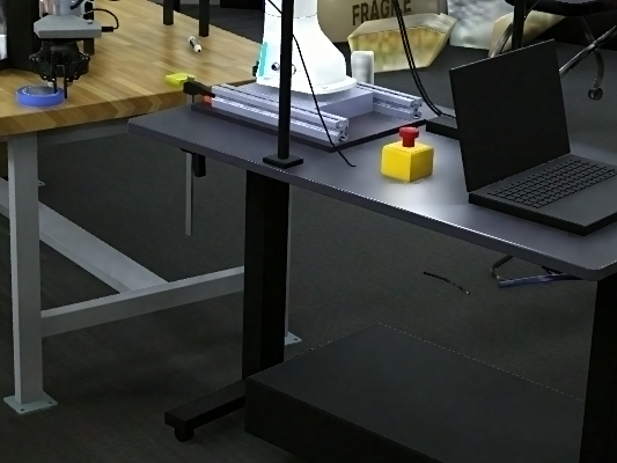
Operator: How far back from the lens is the emergency stop button box at pixel (409, 169)? Round it.
Robot: It's 3.1 m away.
Operator: Work out how far the point at (560, 413) is from the camera's viewpoint. Round it.
Robot: It's 3.4 m away.
Operator: What's farther from the viewpoint: the laptop computer at pixel (511, 142) or the blue tape roll at pixel (41, 92)?
Robot: Looks like the blue tape roll.
Operator: Can you estimate how far the emergency stop button box at pixel (409, 169) is from the point at (433, 325)? Round it.
Robot: I get 1.3 m.
Operator: Please estimate how far the point at (274, 405) lies from the point at (560, 413). Round it.
Robot: My estimate is 0.6 m.
Operator: What's the distance to the point at (496, 207) from the camera position? Round it.
Robot: About 3.0 m.
